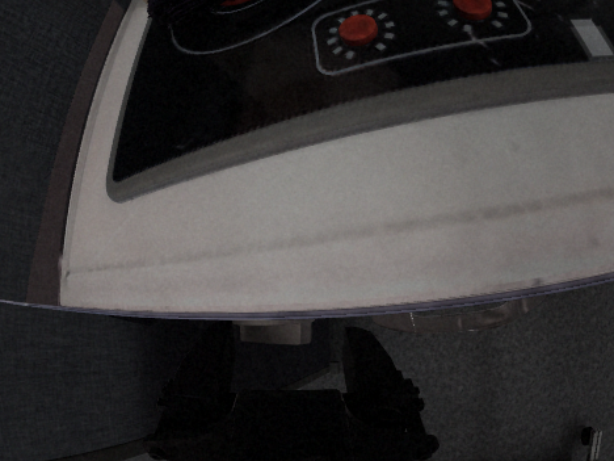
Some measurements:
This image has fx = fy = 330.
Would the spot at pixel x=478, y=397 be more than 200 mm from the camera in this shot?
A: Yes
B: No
A: Yes
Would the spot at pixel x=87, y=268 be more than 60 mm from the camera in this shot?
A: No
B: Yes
B: Yes
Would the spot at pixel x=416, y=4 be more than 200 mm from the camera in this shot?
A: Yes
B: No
B: No
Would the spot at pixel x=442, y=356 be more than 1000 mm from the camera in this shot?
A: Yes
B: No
B: No
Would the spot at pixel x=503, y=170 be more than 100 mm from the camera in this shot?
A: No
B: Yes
A: No
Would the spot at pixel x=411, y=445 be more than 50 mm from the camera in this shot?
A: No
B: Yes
B: Yes
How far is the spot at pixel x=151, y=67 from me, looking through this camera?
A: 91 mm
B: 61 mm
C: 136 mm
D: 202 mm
C: 136 mm
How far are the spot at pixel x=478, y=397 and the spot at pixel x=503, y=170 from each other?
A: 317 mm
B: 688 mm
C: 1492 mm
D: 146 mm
B: 688 mm
